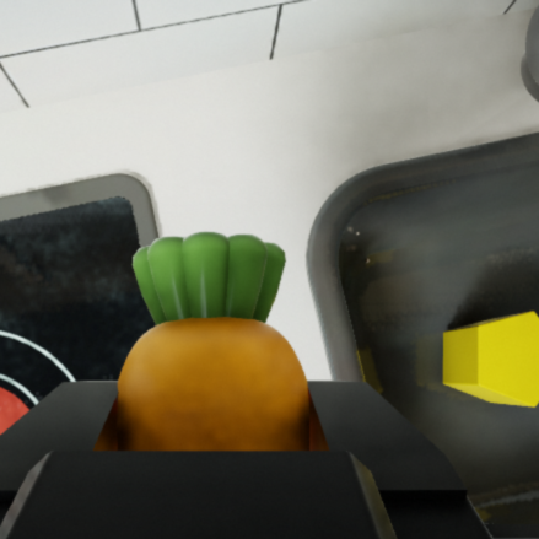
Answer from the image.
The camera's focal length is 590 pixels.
### How far is it, along the gripper's heading, from the fingertips to the yellow block at (x=513, y=364)? A rough figure will do. Don't use digits.
twelve centimetres

### Left or right of the claw is the yellow block at (x=513, y=364)?
right

